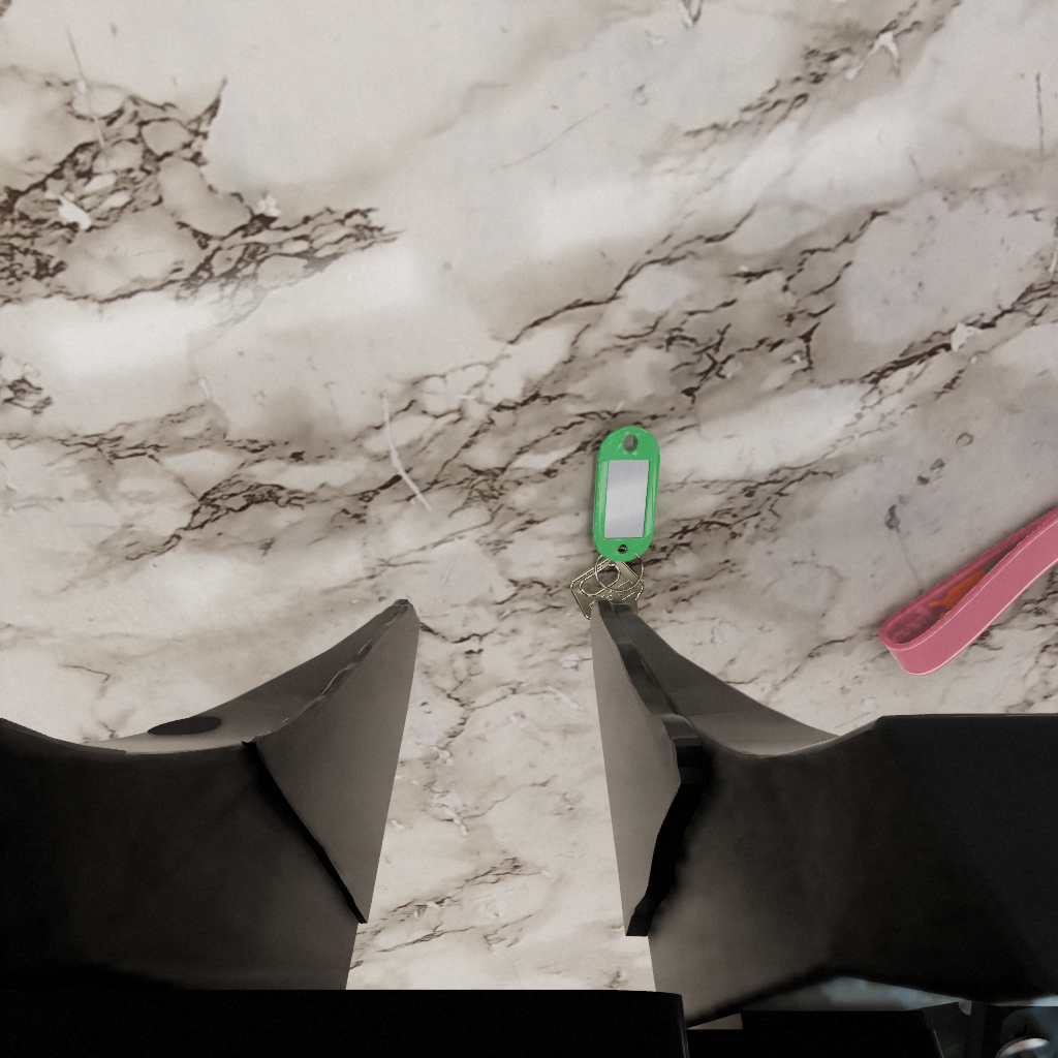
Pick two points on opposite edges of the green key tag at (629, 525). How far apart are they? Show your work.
True size ≈ 2.3 cm
Edges: (593, 519), (653, 530)
Apparent size = √((653 - 593)² + (530 - 519)²) = 61 px
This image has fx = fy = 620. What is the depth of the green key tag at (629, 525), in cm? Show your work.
Distance = focal length × true size / apparent size = 620 × 2.3 / 61 = 23.4 cm
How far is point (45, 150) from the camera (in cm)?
17.4
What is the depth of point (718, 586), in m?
0.238
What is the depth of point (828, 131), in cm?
18.5
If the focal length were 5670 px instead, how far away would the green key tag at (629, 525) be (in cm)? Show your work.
Distance = focal length × true size / apparent size = 5670 × 2.3 / 61 = 213.8 cm
